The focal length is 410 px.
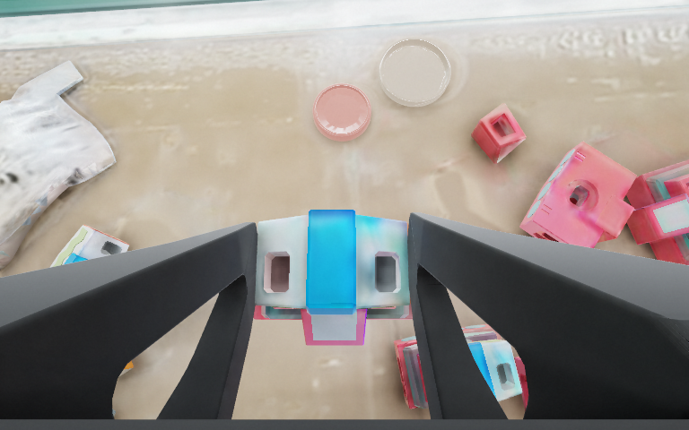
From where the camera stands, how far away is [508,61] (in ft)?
0.785

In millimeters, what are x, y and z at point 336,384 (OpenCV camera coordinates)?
(-4, 83, 203)

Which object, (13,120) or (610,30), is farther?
(610,30)

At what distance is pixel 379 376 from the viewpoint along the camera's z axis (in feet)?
0.668

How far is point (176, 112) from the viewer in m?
0.233

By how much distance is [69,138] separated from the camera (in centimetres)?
22.0

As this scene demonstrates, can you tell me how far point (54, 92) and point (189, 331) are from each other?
0.155 metres

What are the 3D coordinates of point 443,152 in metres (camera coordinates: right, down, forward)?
(0.055, -0.034, 0.228)

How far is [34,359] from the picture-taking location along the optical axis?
0.032 meters

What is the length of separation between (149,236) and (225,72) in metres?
0.102

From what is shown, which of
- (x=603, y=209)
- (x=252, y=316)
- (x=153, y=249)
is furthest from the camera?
(x=603, y=209)

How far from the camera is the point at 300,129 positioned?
0.231 meters

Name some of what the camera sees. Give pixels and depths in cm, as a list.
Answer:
- red block (572,205): 19.3 cm
- round cap (426,73): 23.5 cm
- pink cap (343,120): 22.6 cm

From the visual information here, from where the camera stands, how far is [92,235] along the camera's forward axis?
0.195 metres

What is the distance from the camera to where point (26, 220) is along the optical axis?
0.213 meters

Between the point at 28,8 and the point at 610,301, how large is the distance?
33.6 centimetres

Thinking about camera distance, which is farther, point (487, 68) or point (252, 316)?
point (487, 68)

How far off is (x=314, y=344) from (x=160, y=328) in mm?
72
